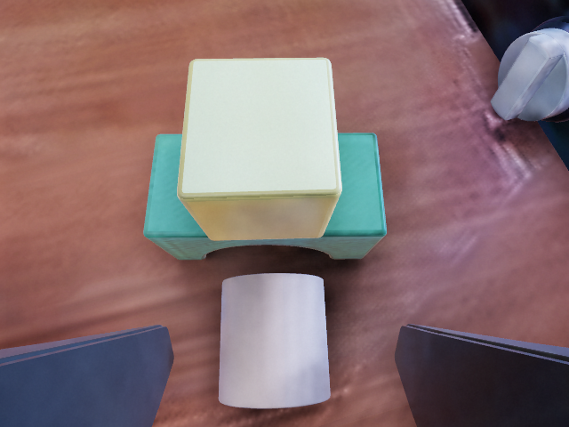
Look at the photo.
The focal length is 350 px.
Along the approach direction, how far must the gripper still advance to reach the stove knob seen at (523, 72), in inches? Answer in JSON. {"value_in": 2.5}
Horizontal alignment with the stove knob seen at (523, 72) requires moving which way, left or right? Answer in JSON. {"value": "right"}
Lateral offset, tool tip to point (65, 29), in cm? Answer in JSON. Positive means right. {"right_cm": -9.3}
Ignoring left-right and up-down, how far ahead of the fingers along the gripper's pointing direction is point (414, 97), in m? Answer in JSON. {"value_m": 0.083}
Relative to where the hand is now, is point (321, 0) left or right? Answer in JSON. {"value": "right"}
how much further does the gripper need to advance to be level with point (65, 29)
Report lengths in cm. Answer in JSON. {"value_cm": 10.9}
